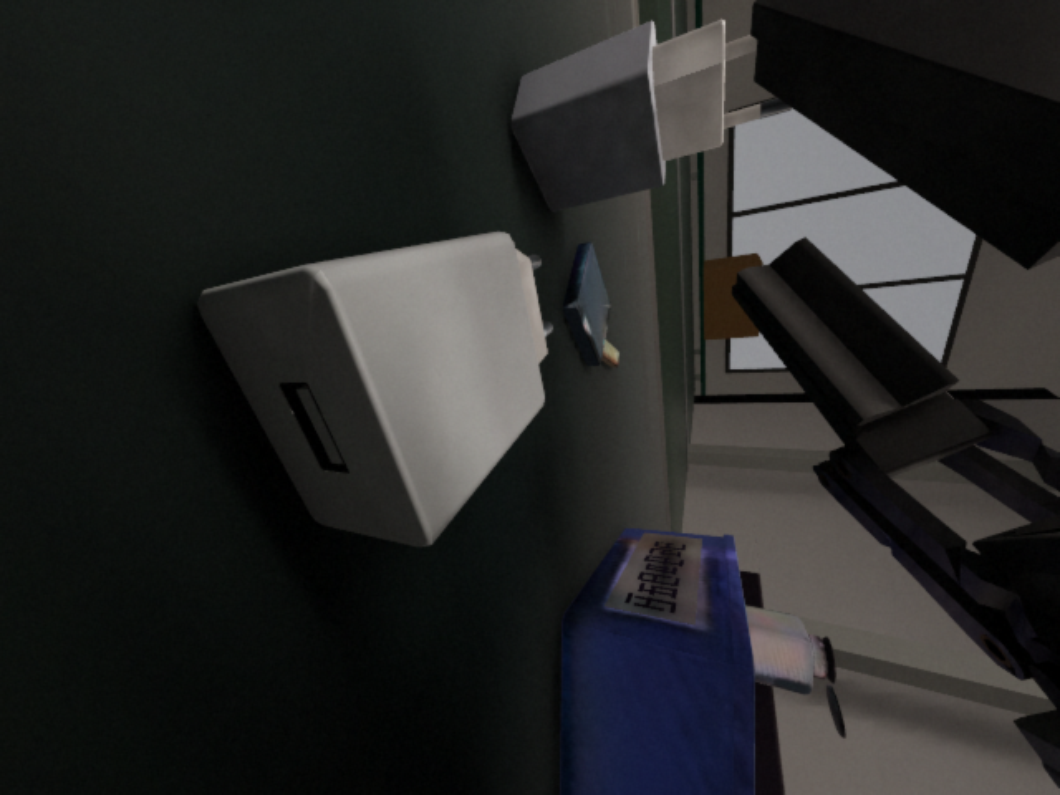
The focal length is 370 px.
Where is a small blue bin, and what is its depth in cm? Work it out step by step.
Pixel: (625, 658)
Edges: (561, 661), (753, 661)
Size in the image = 753 − 561 = 192 px
Physical size ≈ 7.2 cm
Distance from the camera = focal length × physical size / size in the image = 370 × 7.2 / 192 = 13.9 cm
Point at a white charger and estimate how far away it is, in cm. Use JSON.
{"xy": [570, 130], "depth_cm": 11.5}
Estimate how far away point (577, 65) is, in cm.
11.3
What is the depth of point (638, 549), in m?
0.228
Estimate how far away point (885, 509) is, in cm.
9.0
